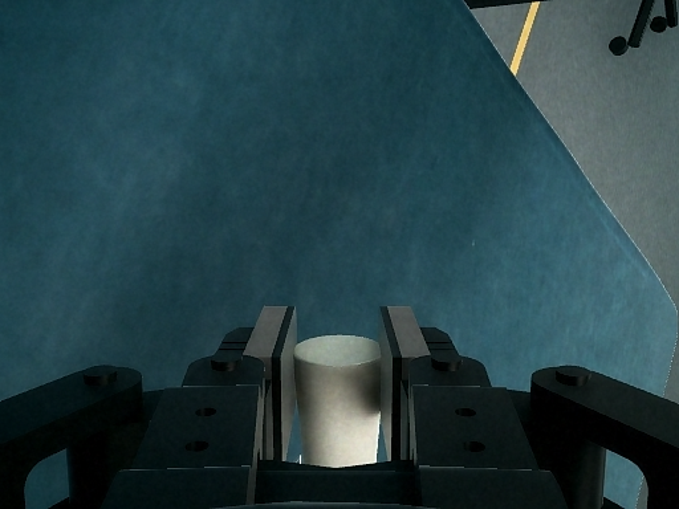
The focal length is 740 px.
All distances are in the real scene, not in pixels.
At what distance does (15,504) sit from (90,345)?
0.623ft

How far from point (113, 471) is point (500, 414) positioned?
5.8cm

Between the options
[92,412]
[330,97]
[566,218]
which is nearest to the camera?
[92,412]

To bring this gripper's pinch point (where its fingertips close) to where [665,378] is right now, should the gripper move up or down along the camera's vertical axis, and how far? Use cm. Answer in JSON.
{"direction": "down", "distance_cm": 11.3}

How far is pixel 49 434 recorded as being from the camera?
0.10 m

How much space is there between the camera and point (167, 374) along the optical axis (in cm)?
30.3

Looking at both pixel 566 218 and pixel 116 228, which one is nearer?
pixel 116 228

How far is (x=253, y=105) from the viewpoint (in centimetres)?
32.0

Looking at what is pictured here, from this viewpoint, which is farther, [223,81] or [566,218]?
[566,218]

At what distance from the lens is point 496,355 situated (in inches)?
20.16

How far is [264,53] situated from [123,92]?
0.239 ft

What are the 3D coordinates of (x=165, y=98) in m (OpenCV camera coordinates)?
(-0.068, -0.060, 0.286)

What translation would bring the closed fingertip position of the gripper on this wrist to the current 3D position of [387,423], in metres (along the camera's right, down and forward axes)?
(0.009, 0.008, -0.021)

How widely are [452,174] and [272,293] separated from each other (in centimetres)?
15.6

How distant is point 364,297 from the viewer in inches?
15.49

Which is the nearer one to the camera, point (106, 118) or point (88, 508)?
point (88, 508)

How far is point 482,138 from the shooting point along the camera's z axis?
463 mm

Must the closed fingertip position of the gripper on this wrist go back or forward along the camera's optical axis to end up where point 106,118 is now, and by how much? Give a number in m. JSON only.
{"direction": "forward", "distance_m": 0.113}

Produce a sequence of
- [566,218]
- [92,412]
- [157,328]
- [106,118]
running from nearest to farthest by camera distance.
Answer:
1. [92,412]
2. [106,118]
3. [157,328]
4. [566,218]

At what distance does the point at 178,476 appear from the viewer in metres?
0.07

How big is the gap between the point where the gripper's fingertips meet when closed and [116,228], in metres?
0.15

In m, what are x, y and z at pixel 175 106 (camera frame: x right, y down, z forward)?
(-0.064, -0.058, 0.290)

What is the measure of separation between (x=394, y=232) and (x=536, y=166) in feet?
0.55

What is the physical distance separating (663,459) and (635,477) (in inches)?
30.05

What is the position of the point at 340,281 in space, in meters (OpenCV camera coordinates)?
(0.000, 0.014, 0.377)

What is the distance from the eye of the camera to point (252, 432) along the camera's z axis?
0.08 m

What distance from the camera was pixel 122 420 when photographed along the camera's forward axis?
10.8 cm
